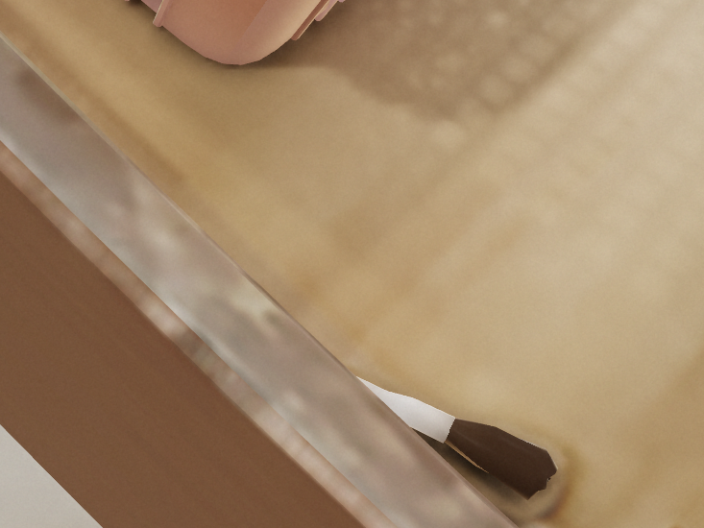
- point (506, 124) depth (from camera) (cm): 30.5
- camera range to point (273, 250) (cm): 27.9
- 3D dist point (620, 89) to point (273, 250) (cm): 7.8
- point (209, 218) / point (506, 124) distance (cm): 5.9
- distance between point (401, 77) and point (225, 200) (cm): 4.3
